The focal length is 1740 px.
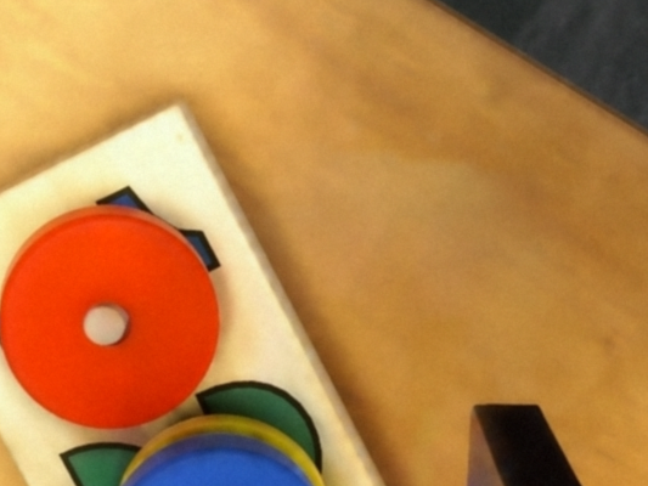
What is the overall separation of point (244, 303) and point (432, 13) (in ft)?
0.191

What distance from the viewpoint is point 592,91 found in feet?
3.873

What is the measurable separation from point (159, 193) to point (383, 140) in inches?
1.60

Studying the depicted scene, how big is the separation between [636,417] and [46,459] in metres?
0.105

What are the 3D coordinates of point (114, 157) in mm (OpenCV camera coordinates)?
(-34, -14, 287)

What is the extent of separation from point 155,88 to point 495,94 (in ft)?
0.191

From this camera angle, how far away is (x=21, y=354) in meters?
0.283

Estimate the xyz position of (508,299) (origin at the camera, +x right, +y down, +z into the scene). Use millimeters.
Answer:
(32, 10, 308)

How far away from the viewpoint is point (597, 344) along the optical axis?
0.311 metres

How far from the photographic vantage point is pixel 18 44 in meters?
0.294

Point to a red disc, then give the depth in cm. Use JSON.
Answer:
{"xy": [130, 248], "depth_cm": 28.0}

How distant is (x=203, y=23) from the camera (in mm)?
295

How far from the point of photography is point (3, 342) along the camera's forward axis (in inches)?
11.13

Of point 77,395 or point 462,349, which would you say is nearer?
point 77,395

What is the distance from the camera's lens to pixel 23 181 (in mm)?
287

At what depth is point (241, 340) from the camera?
29.4 centimetres
